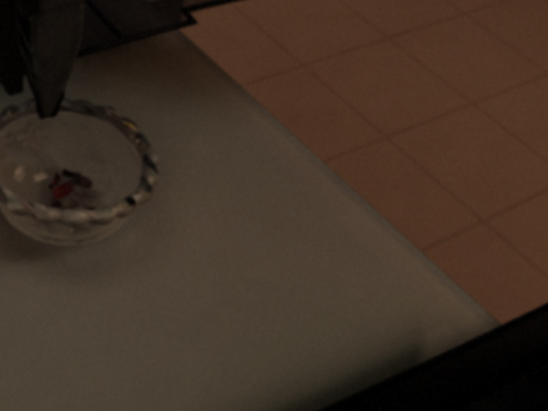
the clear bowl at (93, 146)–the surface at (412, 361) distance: 18.9 centimeters.
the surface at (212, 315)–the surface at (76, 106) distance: 12.8 centimeters.
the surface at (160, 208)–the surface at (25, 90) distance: 11.6 centimeters.
